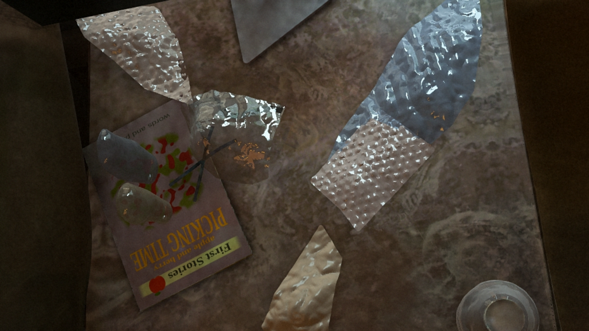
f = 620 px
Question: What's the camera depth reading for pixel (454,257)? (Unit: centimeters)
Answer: 68.5 cm

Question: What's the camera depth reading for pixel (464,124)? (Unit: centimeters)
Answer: 71.9 cm

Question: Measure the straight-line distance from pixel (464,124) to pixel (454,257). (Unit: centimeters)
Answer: 15.3 cm

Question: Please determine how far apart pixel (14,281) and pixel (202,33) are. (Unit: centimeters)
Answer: 38.3 cm

